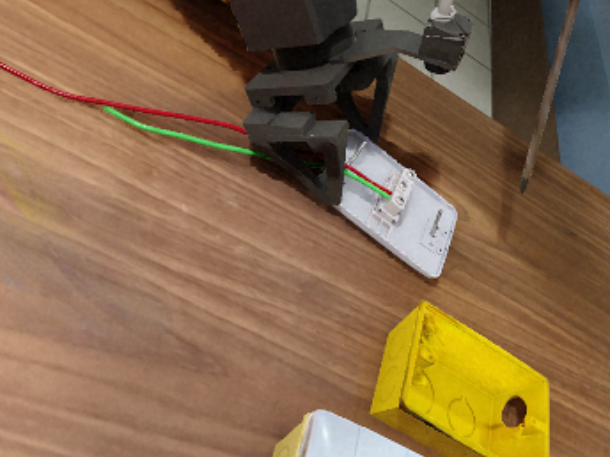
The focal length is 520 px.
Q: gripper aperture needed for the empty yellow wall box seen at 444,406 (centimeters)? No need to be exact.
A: My estimate is 8 cm.
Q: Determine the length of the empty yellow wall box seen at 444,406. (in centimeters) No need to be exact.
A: I'd put the empty yellow wall box seen at 444,406 at 12 cm.
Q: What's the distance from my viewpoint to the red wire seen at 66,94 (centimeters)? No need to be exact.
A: Its depth is about 32 cm.
